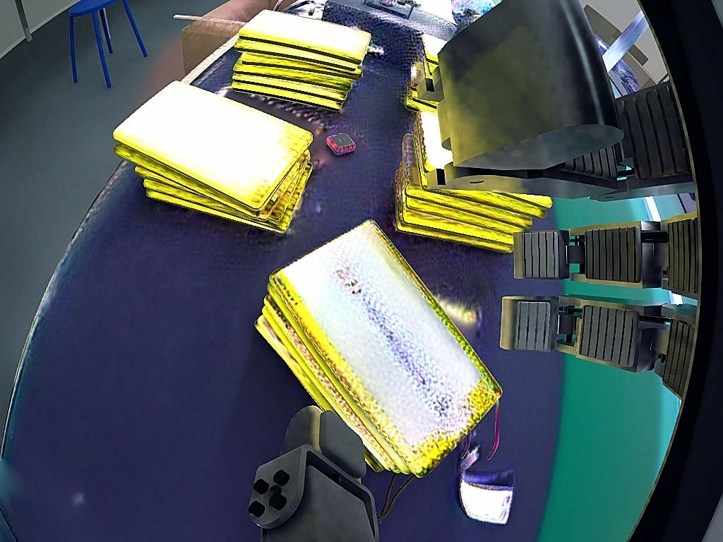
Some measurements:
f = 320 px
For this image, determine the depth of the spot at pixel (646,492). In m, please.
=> around 0.216 meters
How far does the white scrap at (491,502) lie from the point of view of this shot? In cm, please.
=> around 17.3 centimeters
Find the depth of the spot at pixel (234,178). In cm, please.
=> around 14.6 centimeters
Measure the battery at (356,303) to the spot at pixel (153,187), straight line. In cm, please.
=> around 16.4 centimeters
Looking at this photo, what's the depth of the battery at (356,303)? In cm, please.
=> around 13.8 centimeters
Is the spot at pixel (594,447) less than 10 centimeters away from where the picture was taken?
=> no
